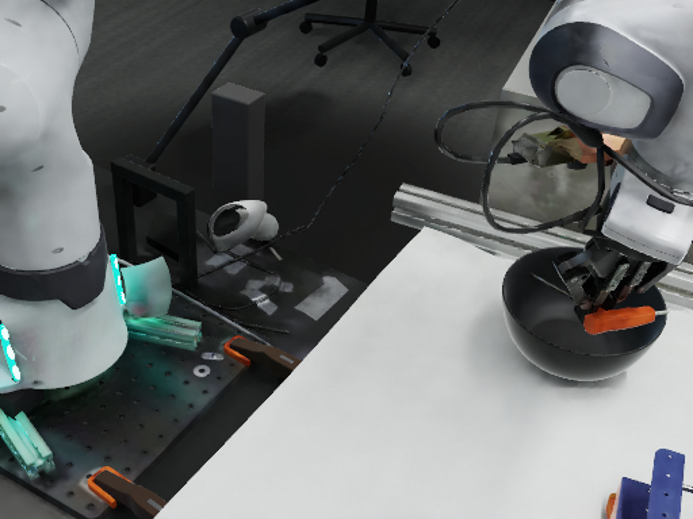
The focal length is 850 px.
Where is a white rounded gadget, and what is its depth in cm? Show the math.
Position in the image: (265, 230)
Opposite edges: (207, 231), (271, 216)
Apparent size = √((271 − 207)² + (231 − 216)²) = 66 px
Actual size ≈ 9.1 cm
Depth = focal length × actual size ÷ apparent size = 850 × 9.1 ÷ 66 = 117.2 cm
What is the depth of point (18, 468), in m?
0.829
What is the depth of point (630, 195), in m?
0.648
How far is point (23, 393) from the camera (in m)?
0.849
